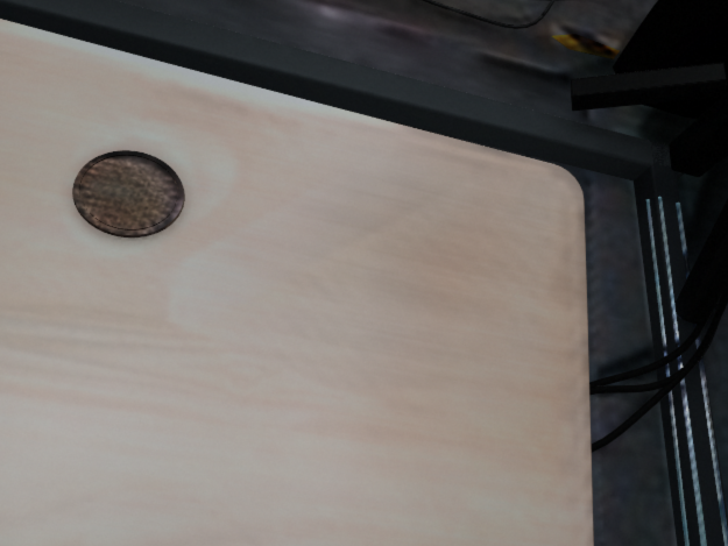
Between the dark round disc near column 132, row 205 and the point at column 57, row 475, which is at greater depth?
The dark round disc near column 132, row 205, by depth.
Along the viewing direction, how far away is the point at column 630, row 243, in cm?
Roughly 122.5cm.
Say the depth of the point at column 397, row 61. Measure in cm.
Close to 125.8cm.
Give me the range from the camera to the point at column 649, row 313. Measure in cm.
116.9cm.
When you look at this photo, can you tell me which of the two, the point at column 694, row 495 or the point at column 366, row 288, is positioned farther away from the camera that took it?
The point at column 694, row 495 is the farther one.
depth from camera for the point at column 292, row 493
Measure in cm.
30.1cm, roughly.
